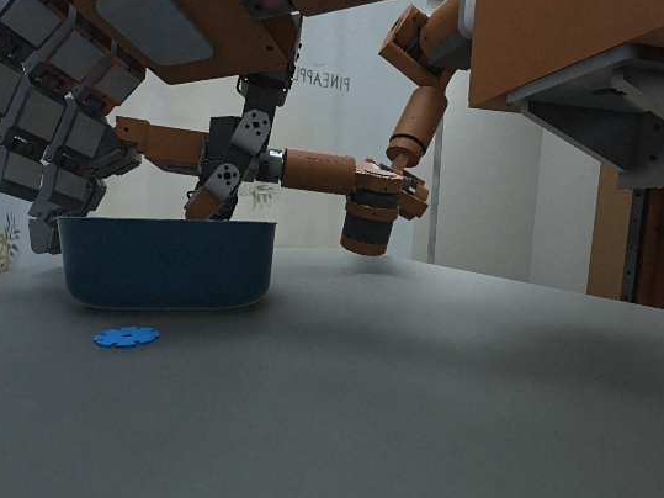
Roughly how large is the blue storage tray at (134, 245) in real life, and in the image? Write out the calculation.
Physical size: about 14.1 cm
Edge pixels: (62, 262), (272, 267)
Apparent size = sqrt((272 - 62)^2 + (267 - 262)^2) = 210 px
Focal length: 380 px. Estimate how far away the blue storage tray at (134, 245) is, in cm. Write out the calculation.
Depth = focal length * physical size / apparent size = 380 * 14.1 / 210 = 25.5 cm
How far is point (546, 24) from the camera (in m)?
0.46
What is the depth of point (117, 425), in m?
0.12
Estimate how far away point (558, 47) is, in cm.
44.0
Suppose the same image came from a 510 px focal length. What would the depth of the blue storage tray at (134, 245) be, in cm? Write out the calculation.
Depth = focal length * physical size / apparent size = 510 * 14.1 / 210 = 34.2 cm
